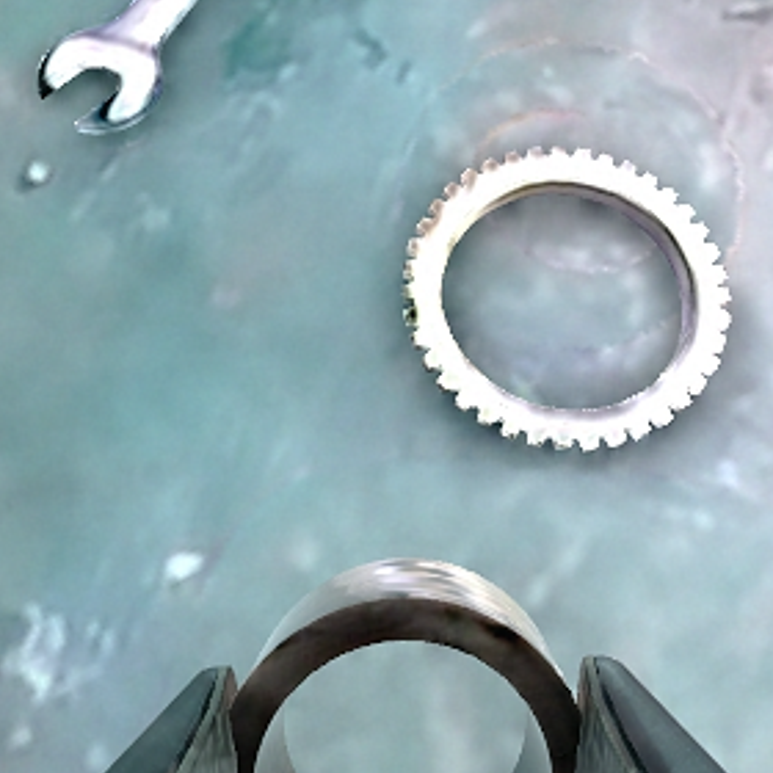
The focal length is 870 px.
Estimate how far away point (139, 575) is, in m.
0.19
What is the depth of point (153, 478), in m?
0.20
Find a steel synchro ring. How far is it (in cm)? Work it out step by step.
Pixel: (589, 421)
Edge pixels: (403, 298), (728, 298)
Size in the image = 728 − 403 = 325 px
Physical size ≈ 8.0 cm
Depth = focal length × physical size / size in the image = 870 × 8.0 / 325 = 21.4 cm
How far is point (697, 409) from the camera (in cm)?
21.5
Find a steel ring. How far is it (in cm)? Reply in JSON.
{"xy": [498, 633], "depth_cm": 8.8}
